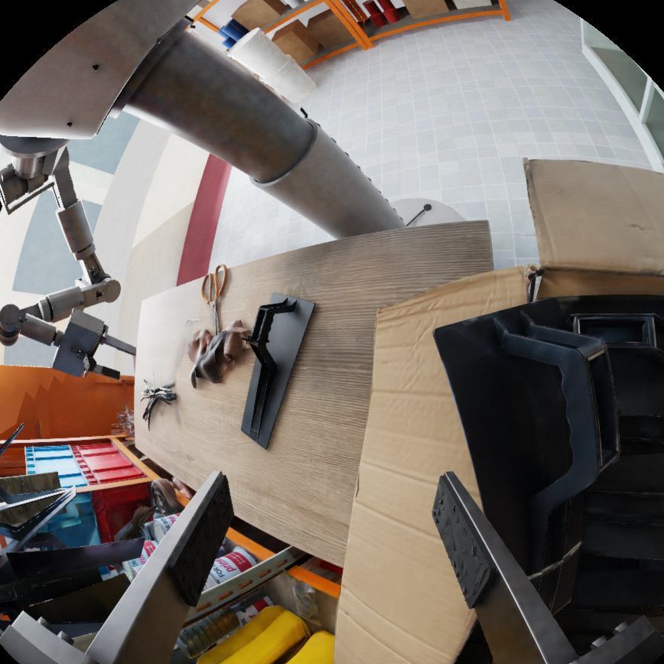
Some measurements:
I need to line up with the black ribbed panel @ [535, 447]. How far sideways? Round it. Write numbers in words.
Fourteen centimetres right.
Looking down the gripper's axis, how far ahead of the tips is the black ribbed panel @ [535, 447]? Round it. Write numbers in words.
Five centimetres.
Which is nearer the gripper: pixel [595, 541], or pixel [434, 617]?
Pixel [434, 617].
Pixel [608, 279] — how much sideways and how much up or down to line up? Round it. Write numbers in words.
Twenty-three centimetres right / eleven centimetres up.
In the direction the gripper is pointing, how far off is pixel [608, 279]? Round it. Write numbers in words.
Eight centimetres.
